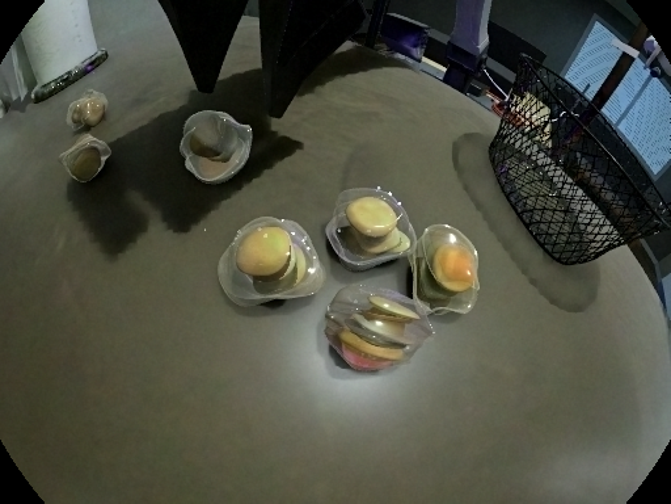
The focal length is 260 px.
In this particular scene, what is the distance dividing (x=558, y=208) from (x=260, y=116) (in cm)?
31.2

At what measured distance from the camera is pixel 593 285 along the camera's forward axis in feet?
0.55

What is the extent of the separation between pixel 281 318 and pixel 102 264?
0.366 feet

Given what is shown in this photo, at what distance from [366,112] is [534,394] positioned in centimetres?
25.7

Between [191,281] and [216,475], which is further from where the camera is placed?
[191,281]

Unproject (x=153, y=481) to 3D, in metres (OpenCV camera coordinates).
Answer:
(-0.081, 0.102, 0.066)

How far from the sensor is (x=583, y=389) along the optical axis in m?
0.12

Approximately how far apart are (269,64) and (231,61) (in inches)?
9.38

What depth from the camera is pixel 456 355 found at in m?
0.12

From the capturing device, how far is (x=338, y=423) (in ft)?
0.32

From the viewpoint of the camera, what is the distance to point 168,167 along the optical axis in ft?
0.50

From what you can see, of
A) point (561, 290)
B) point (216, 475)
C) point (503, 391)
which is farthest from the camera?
point (561, 290)

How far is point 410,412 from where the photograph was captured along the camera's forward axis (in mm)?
104

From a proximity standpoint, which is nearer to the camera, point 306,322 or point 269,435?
point 269,435

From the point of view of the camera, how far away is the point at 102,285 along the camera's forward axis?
4.15 inches

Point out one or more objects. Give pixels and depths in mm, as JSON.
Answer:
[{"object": "clear packet", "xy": [211, 155], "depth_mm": 136}, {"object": "black basket", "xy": [566, 253], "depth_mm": 174}]

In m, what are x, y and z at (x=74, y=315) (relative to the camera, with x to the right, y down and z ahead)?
(-0.145, 0.035, 0.092)

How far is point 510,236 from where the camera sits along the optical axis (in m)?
0.17
